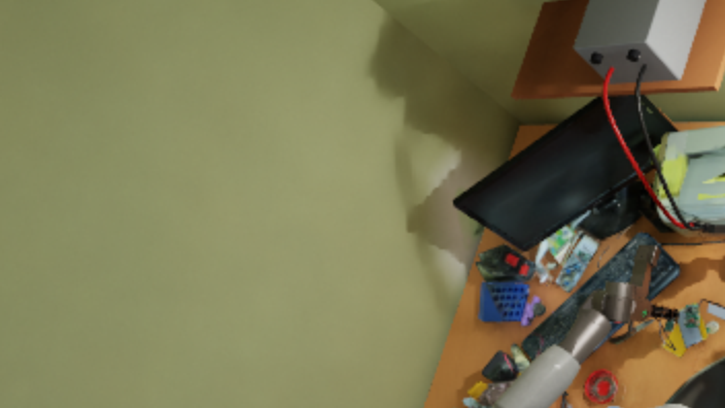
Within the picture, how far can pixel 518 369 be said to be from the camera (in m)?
2.279

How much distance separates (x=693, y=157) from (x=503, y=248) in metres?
0.597

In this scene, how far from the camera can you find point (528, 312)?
233.6cm

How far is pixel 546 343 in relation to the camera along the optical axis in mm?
2233

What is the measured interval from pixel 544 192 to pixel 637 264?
38.1cm

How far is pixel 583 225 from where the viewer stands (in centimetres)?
233.1

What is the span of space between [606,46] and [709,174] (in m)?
0.566

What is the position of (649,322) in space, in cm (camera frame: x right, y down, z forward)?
(73.1, 29.8, 208.3)

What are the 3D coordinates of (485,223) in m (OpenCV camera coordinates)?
(0.338, 0.054, 2.233)

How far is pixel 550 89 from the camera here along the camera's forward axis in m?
1.846

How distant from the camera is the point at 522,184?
2.143 m

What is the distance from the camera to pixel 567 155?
2.088 metres

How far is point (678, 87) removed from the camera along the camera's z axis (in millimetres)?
1615

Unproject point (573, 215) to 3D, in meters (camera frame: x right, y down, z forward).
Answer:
(0.582, 0.033, 2.265)

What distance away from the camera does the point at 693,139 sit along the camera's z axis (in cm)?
201.7

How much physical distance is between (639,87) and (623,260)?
2.294 ft
